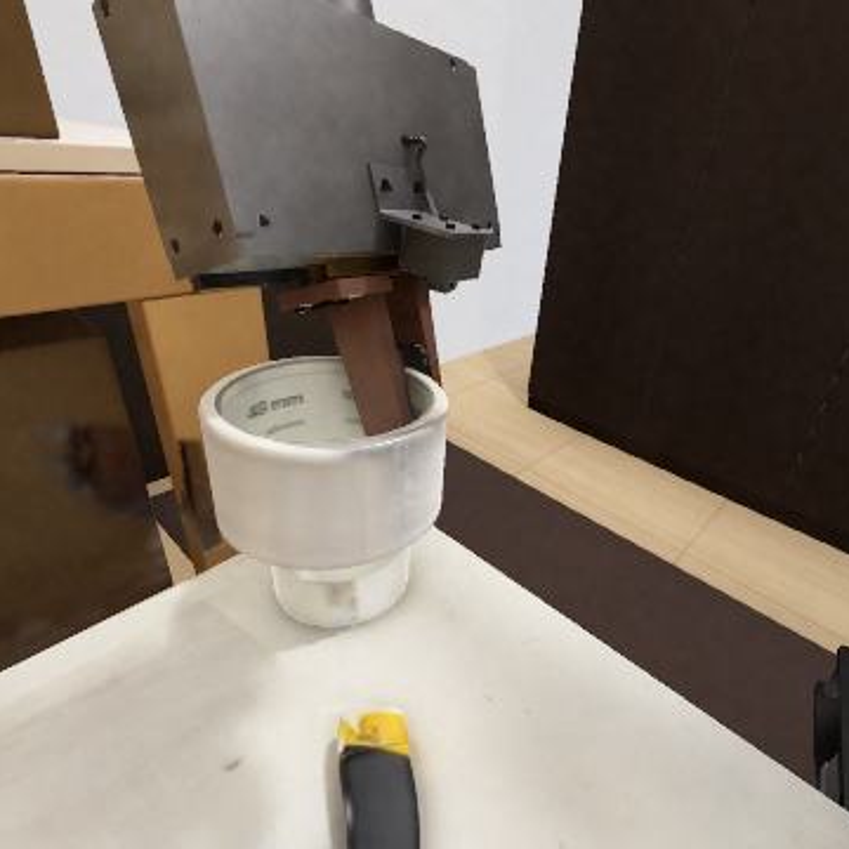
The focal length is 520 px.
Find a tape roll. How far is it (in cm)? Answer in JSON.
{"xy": [314, 475], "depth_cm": 16.3}
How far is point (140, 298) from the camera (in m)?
0.461
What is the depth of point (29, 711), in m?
0.308
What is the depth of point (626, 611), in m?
1.325
